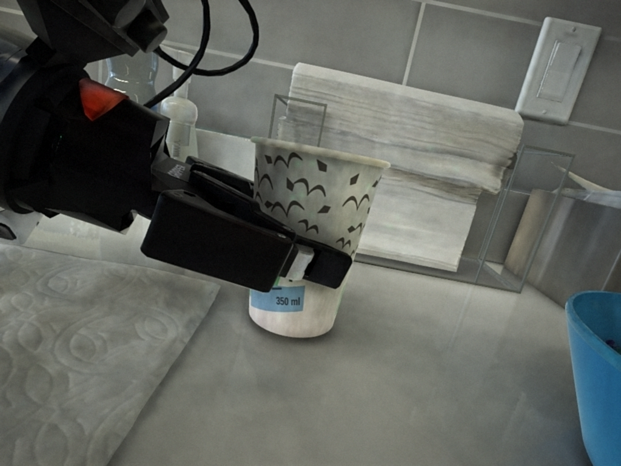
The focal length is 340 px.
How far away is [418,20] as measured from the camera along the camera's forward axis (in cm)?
42.1

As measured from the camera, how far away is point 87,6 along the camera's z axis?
0.137m

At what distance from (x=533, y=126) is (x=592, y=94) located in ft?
0.255

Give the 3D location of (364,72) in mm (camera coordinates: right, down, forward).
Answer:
(71, -210, 440)

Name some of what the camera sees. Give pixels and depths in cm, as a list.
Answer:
- folded paper towel (391, 88): 33.6 cm

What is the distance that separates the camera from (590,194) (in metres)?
0.376

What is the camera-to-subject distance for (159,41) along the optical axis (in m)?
0.199

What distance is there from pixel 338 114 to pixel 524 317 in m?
0.266

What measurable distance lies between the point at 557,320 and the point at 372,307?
0.641ft

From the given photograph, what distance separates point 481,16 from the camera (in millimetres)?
417

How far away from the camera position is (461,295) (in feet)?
1.119

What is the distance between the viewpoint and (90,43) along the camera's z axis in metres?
0.170

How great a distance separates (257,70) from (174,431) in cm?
42.7

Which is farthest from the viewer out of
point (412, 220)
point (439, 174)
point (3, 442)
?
point (412, 220)

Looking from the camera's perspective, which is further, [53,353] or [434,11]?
[434,11]

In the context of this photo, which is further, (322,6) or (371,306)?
(322,6)

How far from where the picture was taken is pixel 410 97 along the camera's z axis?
33.1 cm

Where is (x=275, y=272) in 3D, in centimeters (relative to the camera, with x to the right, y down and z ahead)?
(-1.6, 1.8, 15.1)
